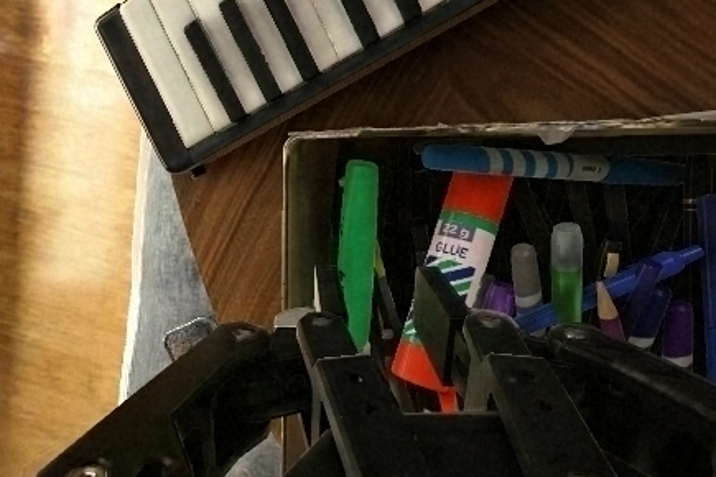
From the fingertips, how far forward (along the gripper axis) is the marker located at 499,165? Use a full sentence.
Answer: The gripper's remaining advance to be level with the marker located at 499,165 is 54 millimeters.
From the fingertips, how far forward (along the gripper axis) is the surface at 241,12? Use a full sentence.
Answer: The gripper's remaining advance to be level with the surface at 241,12 is 125 millimeters.
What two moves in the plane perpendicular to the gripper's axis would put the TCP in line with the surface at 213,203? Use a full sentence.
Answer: To center the surface at 213,203 on the tool axis, the gripper moves 77 millimeters left and 11 millimeters down.
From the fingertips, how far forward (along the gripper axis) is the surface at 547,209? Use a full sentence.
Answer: The gripper's remaining advance to be level with the surface at 547,209 is 97 millimeters.
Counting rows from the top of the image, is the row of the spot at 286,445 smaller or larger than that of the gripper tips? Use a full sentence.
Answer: The row number is larger for the spot at 286,445.
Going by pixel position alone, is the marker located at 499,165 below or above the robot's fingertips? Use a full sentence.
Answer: The marker located at 499,165 appears above the robot's fingertips in the photo.
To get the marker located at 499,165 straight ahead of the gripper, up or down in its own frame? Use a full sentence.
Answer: In the gripper frame, pointing straight at the marker located at 499,165 requires the gripper to move up.
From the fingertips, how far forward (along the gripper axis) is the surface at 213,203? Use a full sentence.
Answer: The gripper's remaining advance to be level with the surface at 213,203 is 164 millimeters.
